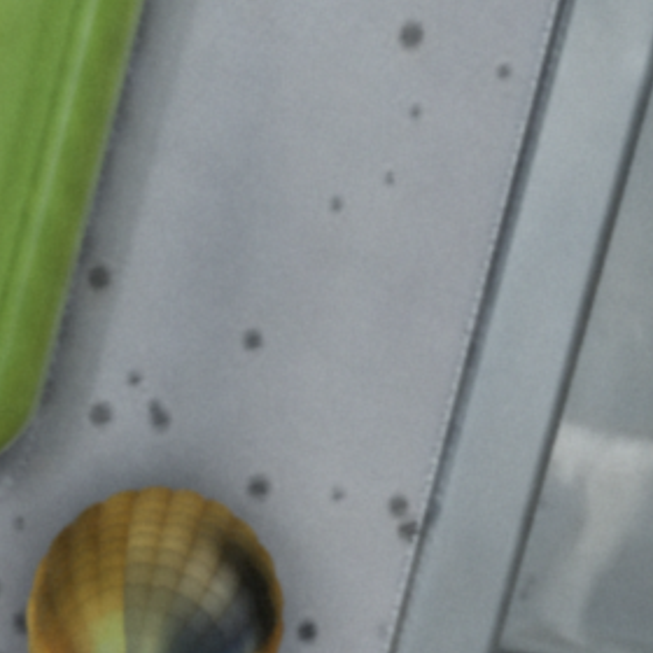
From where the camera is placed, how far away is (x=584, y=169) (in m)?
0.144

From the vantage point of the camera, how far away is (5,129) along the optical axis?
129 millimetres

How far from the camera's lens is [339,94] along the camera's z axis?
144mm

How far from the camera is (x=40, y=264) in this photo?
0.129m

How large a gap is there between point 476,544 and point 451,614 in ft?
0.037

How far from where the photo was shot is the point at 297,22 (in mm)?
144

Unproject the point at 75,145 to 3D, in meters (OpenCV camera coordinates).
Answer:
(-0.034, -0.024, 0.130)

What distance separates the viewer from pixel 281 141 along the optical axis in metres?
0.143

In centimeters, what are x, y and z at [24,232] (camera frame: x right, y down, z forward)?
(-4.0, -1.2, 12.9)

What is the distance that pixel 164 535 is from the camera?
4.66 inches

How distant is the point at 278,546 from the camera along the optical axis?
14.2 cm

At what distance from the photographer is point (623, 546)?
21.4cm

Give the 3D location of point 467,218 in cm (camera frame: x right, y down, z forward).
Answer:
(2.0, -1.5, 14.6)
